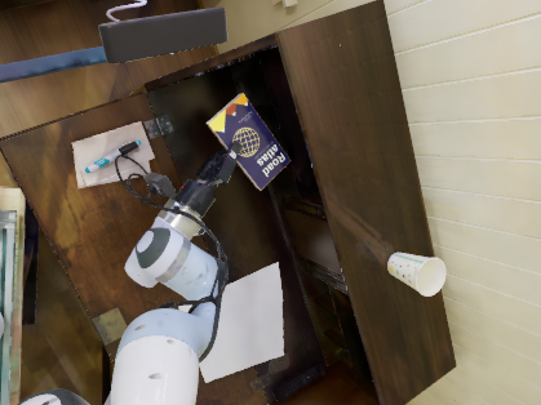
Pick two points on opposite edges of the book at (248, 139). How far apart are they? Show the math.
Physical size: about 19.5 cm
Endpoints: (223, 107), (276, 175)
Size in the image = sqrt((276 - 223)^2 + (175 - 107)^2) = 86 px
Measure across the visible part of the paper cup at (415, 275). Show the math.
Physical size: about 7.7 cm
Endpoints: (413, 288), (419, 255)
Size in the image = sqrt((419 - 413)^2 + (288 - 255)^2) = 34 px
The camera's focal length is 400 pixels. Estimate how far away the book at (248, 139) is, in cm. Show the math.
Depth = focal length * physical size / size in the image = 400 * 19.5 / 86 = 90.7 cm
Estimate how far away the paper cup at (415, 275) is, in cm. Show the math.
Depth = focal length * physical size / size in the image = 400 * 7.7 / 34 = 90.6 cm
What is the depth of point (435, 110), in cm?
88.9
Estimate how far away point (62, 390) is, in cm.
42.0
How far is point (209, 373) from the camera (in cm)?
113.3
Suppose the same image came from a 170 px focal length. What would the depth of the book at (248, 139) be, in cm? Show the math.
Depth = focal length * physical size / size in the image = 170 * 19.5 / 86 = 38.5 cm
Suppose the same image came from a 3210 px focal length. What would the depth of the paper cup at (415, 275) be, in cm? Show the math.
Depth = focal length * physical size / size in the image = 3210 * 7.7 / 34 = 727.0 cm
